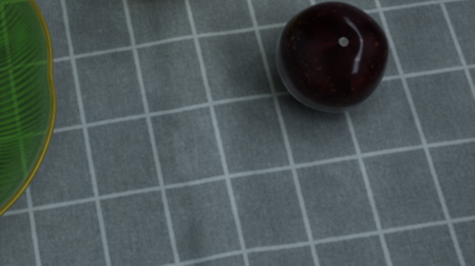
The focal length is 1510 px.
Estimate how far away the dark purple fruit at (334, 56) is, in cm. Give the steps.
Actual size: about 6.1 cm
Edges: (282, 31), (381, 80)
Apparent size = sqrt((381 - 282)^2 + (80 - 31)^2) = 110 px
Distance from the camera = focal length * actual size / apparent size = 1510 * 6.1 / 110 = 83.7 cm
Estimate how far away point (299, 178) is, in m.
0.853
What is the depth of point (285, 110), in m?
0.878
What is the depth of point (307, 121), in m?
0.874
